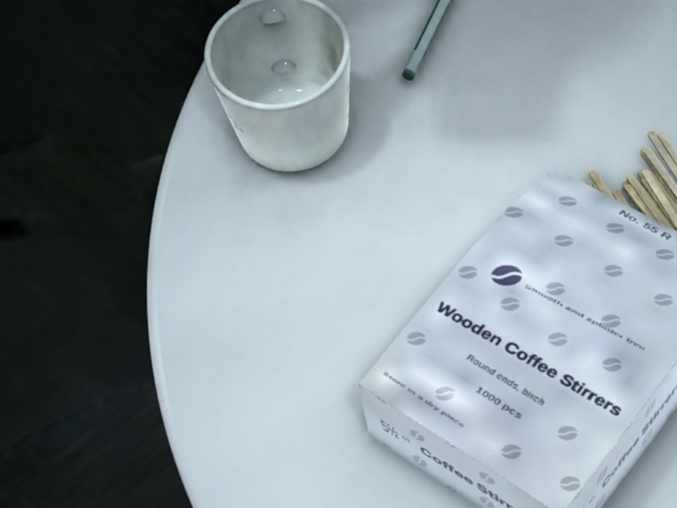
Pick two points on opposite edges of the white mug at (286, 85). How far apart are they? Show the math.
Actual size: about 8.8 cm
Endpoints: (213, 85), (349, 85)
Size in the image = 349 - 213 = 136 px
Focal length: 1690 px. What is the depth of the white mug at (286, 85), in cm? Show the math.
Depth = focal length * actual size / size in the image = 1690 * 8.8 / 136 = 109.4 cm
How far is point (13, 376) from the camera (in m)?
1.931
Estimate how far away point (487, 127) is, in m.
1.163
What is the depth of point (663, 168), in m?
1.130
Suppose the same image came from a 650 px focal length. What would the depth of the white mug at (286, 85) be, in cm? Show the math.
Depth = focal length * actual size / size in the image = 650 * 8.8 / 136 = 42.1 cm
